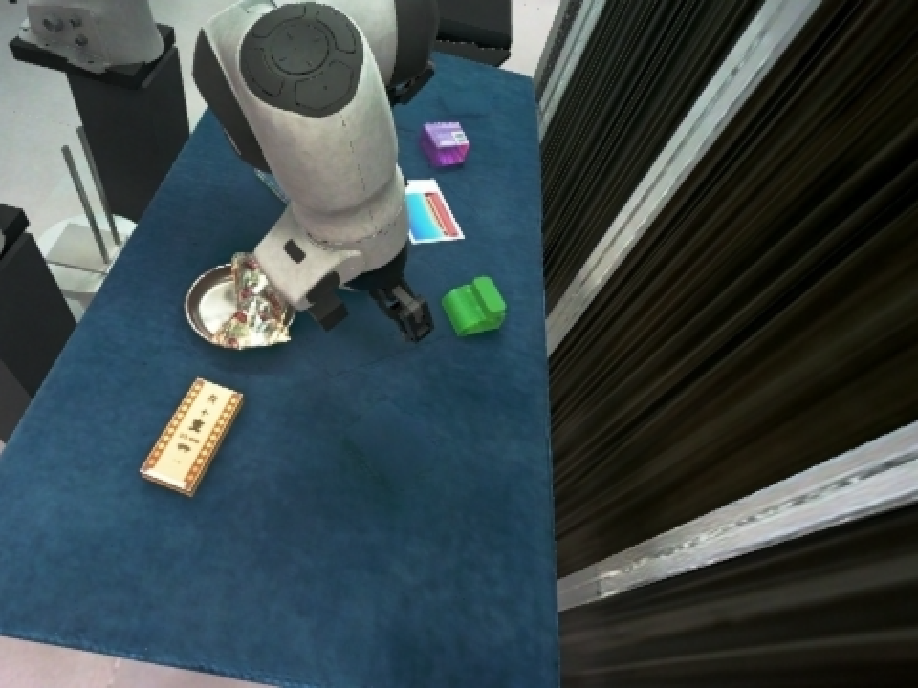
Q1. Ignore everything else; how wide is the green toy block? Give it in metres. A rough figure will do. Format: JSON
A1. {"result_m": 0.07}

Q2. what is distance of the purple box at (452, 150) to the camera
Give it in metres. A rough figure will do. Format: JSON
A2. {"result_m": 0.91}

Q3. I'd like to know the distance between the green toy block at (463, 310) and the purple box at (452, 150). Give it in metres. A rough figure will do. Format: JSON
A3. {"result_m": 0.34}

